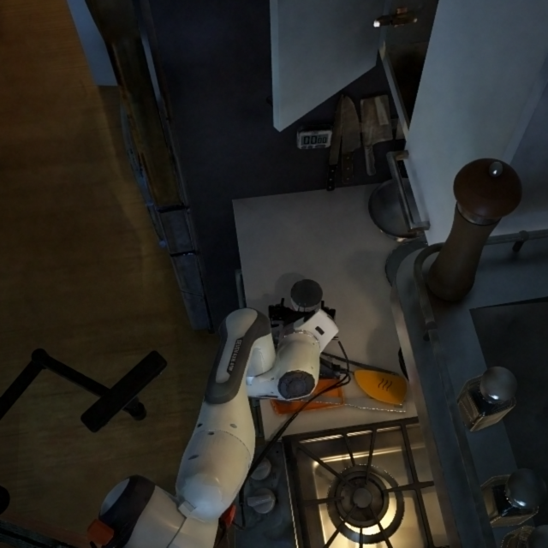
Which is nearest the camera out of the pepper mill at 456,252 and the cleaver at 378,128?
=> the pepper mill
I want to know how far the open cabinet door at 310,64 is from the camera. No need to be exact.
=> 1.2 meters
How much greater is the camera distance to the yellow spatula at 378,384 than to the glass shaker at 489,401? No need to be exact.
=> 0.9 meters
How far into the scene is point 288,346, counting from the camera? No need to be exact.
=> 1.3 meters
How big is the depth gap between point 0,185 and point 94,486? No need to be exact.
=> 0.6 meters
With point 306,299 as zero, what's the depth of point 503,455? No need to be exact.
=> -0.9 meters
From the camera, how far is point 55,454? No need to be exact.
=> 2.4 meters
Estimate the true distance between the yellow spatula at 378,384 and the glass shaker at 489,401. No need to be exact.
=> 0.9 meters
